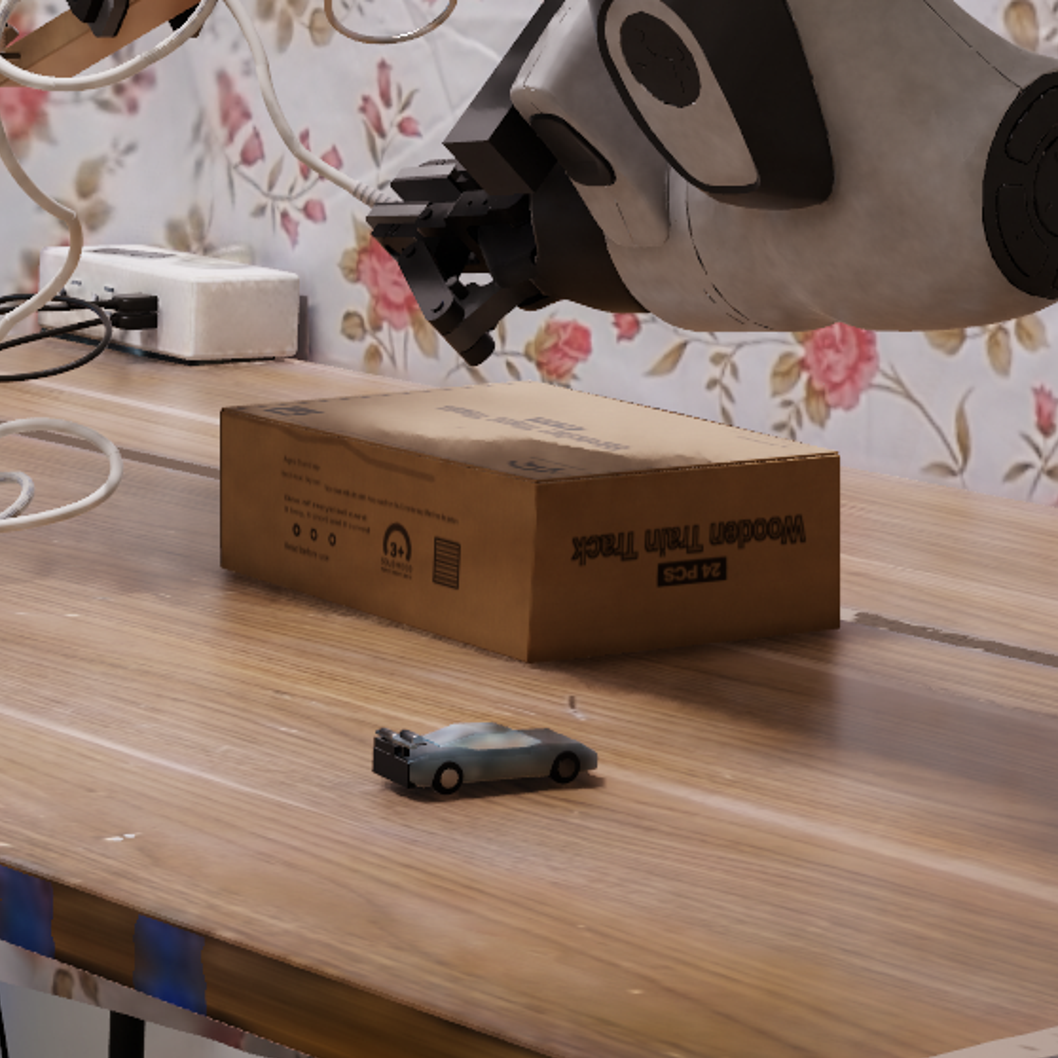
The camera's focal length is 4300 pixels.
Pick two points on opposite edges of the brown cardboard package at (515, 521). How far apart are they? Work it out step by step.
Actual span ≈ 24.7 cm
Opposite edges: (220, 521), (839, 521)
Span in pixels = 839 − 220 = 619 px
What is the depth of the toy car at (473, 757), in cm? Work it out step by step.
Actual span ≈ 6.9 cm
Opposite edges: (371, 764), (593, 749)
Span in pixels = √((593 − 371)² + (764 − 749)²) = 223 px
Depth = focal length × actual span / span in pixels = 4300 × 6.9 / 223 = 133.0 cm
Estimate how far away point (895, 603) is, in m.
1.67
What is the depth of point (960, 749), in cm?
141.8
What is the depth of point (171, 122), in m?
2.34
